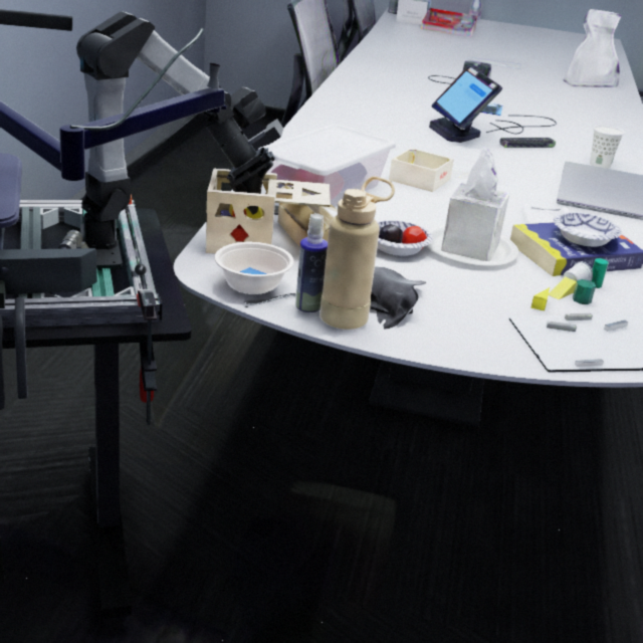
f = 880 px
The white plate at (504, 253) lies at roughly 2.00 meters from the camera.
The tan bottle at (349, 252) lies at roughly 1.55 meters from the camera.
The silver laptop at (626, 197) lies at roughly 2.37 meters from the camera.
The white bowl at (267, 255) lies at roughly 1.79 meters from the camera.
The light wooden box at (430, 173) lies at roughly 2.30 meters from the camera.
